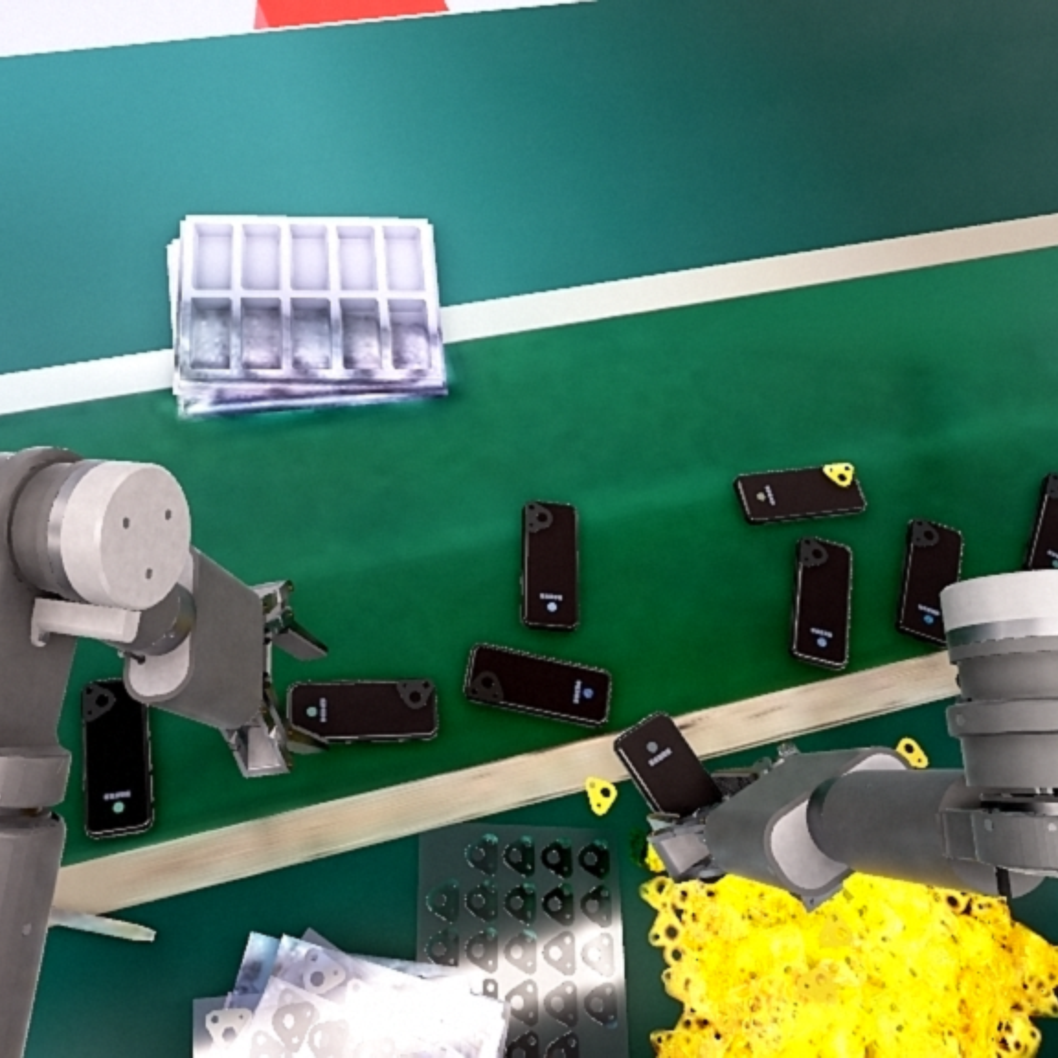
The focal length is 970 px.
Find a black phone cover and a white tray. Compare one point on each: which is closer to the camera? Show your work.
Black phone cover: pixel (114, 731), depth ≈ 71.7 cm
White tray: pixel (364, 311), depth ≈ 88.0 cm
Compare the depths: 71.7 < 88.0
Closer: black phone cover
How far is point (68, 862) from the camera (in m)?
0.686
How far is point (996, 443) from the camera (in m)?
0.910
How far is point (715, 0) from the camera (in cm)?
113.1
